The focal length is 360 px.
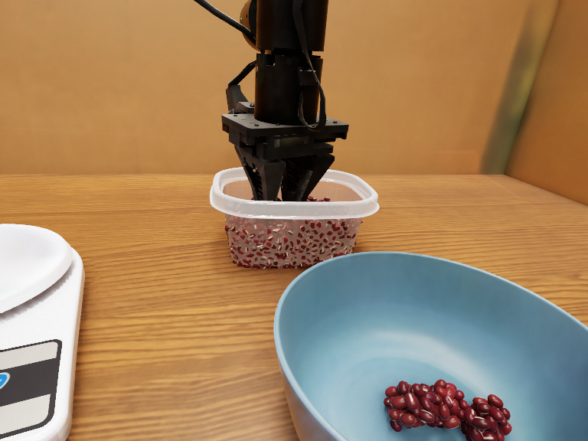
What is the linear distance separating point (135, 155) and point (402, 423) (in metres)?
0.55

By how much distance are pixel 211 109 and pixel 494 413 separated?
0.54 m

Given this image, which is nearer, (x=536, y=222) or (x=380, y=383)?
(x=380, y=383)

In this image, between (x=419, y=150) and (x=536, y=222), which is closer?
(x=536, y=222)

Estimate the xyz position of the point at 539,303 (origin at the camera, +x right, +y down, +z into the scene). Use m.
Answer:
(0.146, 0.049, 0.215)

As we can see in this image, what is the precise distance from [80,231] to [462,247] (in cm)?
43.4

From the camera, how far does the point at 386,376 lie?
0.763ft

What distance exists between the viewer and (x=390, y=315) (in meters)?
0.26

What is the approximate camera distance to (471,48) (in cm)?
65.2

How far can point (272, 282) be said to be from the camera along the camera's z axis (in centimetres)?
32.9

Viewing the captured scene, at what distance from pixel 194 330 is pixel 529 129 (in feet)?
2.48

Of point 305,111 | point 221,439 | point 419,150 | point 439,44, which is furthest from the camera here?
point 419,150

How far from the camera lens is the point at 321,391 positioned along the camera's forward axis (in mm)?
217

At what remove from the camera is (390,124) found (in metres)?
0.67

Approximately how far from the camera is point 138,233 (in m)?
0.40

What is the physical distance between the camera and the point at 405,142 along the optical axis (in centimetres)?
69.6

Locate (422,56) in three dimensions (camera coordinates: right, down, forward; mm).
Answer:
(226, -289, 636)
